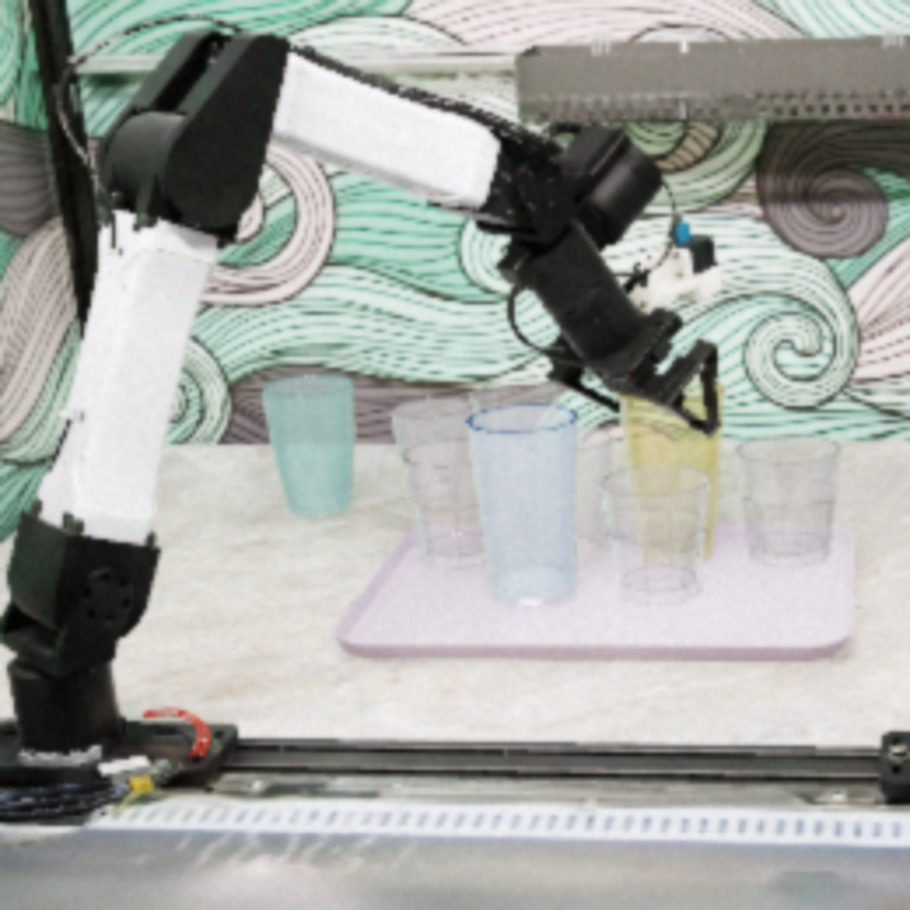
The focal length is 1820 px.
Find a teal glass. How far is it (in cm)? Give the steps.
Position in the image: (302, 421)
Opposite edges: (308, 375), (308, 517)
Span in pixels = 517 − 375 = 142 px
True span ≈ 13.3 cm
Distance from the camera = focal length × true span / span in pixels = 1820 × 13.3 / 142 = 170.5 cm
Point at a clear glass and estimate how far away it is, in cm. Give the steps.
Position in the image: (659, 544)
Opposite edges: (609, 535), (707, 535)
Span in pixels = 707 − 609 = 98 px
True span ≈ 7.3 cm
Distance from the camera = focal length × true span / span in pixels = 1820 × 7.3 / 98 = 135.6 cm
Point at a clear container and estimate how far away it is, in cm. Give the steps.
Position in the image: (799, 481)
Opposite edges: (742, 500), (835, 500)
Span in pixels = 835 − 742 = 93 px
True span ≈ 7.3 cm
Distance from the camera = focal length × true span / span in pixels = 1820 × 7.3 / 93 = 142.9 cm
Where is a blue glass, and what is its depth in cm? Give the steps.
Position in the image: (519, 558)
Opposite edges: (521, 403), (521, 605)
Span in pixels = 605 − 403 = 202 px
True span ≈ 15.8 cm
Distance from the camera = focal length × true span / span in pixels = 1820 × 15.8 / 202 = 142.4 cm
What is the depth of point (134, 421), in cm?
110.6
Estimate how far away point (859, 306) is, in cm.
180.4
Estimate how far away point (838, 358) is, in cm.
182.2
